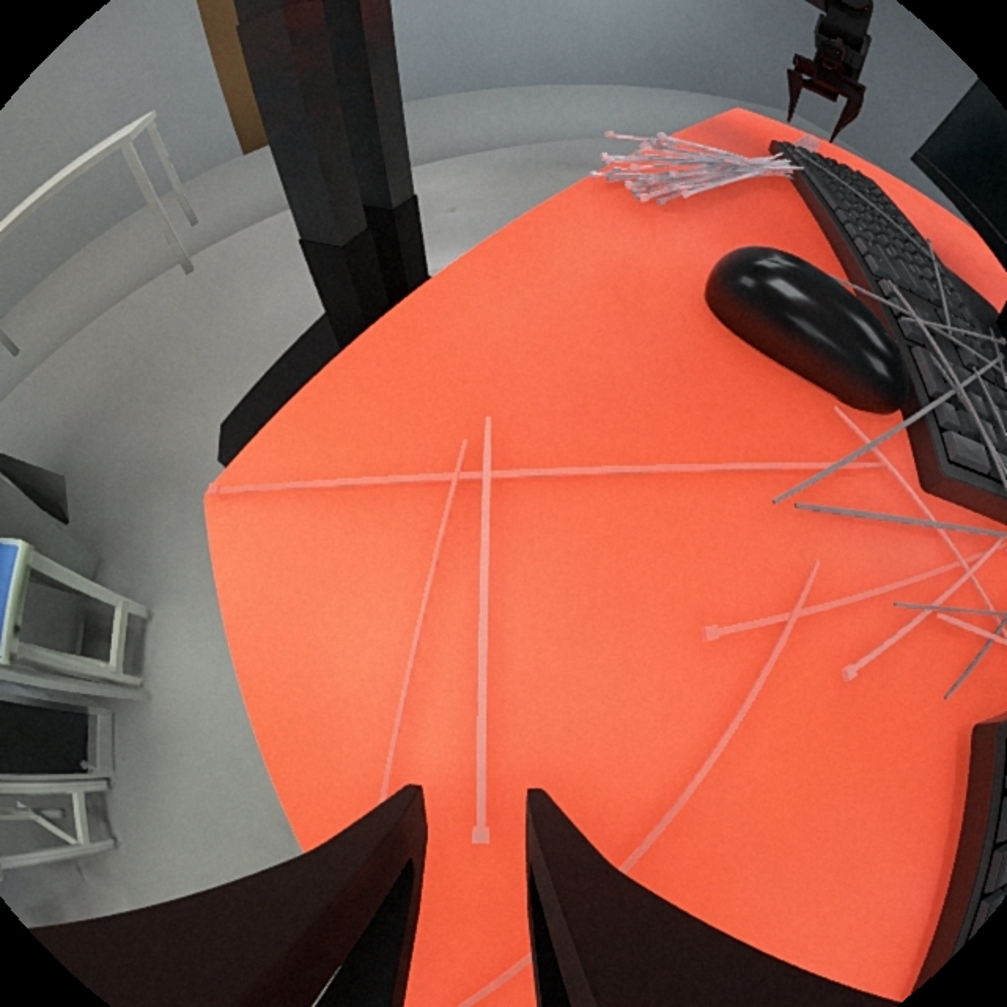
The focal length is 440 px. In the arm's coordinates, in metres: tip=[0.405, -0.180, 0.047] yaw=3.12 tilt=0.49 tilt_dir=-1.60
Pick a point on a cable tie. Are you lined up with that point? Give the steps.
Cable tie: at (584, 469)
Where the gripper would land: (482, 782)
Error right in the image ≈ 0.030 m
Error up in the image ≈ 0.089 m
Image right, in the arm's axes = (cos(yaw), sin(yaw)) = (cos(3.12), sin(3.12)) = (-1.000, 0.022)
Image up, in the arm's axes = (-sin(yaw), cos(yaw)) = (-0.022, -1.000)
Move = error right * image right + error up * image up = 0.030 * (-1.000, 0.022) + 0.089 * (-0.022, -1.000) = (-0.032, -0.088) m
Goal = tip + move = (0.405, -0.180) + (-0.032, -0.088) = (0.373, -0.268) m
Length of the move = sqrt((-0.032)^2 + (-0.088)^2) = 0.094 m
Lined up (within 0.02 m)? 0.094 >= 0.02, so no
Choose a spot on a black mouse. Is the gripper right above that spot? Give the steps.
Black mouse: at (787, 331)
Where the gripper would land: (482, 782)
Error right in the image ≈ 0.119 m
Error up in the image ≈ 0.147 m
Image right, in the arm's axes = (cos(yaw), sin(yaw)) = (cos(3.12), sin(3.12)) = (-1.000, 0.022)
Image up, in the arm's axes = (-sin(yaw), cos(yaw)) = (-0.022, -1.000)
Move = error right * image right + error up * image up = 0.119 * (-1.000, 0.022) + 0.147 * (-0.022, -1.000) = (-0.122, -0.144) m
Goal = tip + move = (0.405, -0.180) + (-0.122, -0.144) = (0.283, -0.324) m
Length of the move = sqrt((-0.122)^2 + (-0.144)^2) = 0.189 m
Lined up (within 0.02 m)? 0.189 >= 0.02, so no
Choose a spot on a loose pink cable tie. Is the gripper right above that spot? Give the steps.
Loose pink cable tie: at (479, 831)
Where the gripper would land: (482, 782)
Error right in the image ≈ -0.002 m
Error up in the image ≈ -0.013 m
Image right, in the arm's axes = (cos(yaw), sin(yaw)) = (cos(3.12), sin(3.12)) = (-1.000, 0.022)
Image up, in the arm's axes = (-sin(yaw), cos(yaw)) = (-0.022, -1.000)
Move = error right * image right + error up * image up = -0.002 * (-1.000, 0.022) + (-0.013) * (-0.022, -1.000) = (0.002, 0.013) m
Goal = tip + move = (0.405, -0.180) + (0.002, 0.013) = (0.407, -0.167) m
Length of the move = sqrt(0.002^2 + 0.013^2) = 0.013 m
Lined up (within 0.02 m)? 0.013 < 0.02, so yes
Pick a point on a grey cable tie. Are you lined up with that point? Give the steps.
Grey cable tie: at (888, 516)
Where the gripper would land: (482, 782)
Error right in the image ≈ 0.152 m
Error up in the image ≈ 0.070 m
Image right, in the arm's axes = (cos(yaw), sin(yaw)) = (cos(3.12), sin(3.12)) = (-1.000, 0.022)
Image up, in the arm's axes = (-sin(yaw), cos(yaw)) = (-0.022, -1.000)
Move = error right * image right + error up * image up = 0.152 * (-1.000, 0.022) + 0.070 * (-0.022, -1.000) = (-0.154, -0.067) m
Goal = tip + move = (0.405, -0.180) + (-0.154, -0.067) = (0.251, -0.247) m
Length of the move = sqrt((-0.154)^2 + (-0.067)^2) = 0.168 m
Lined up (within 0.02 m)? 0.168 >= 0.02, so no
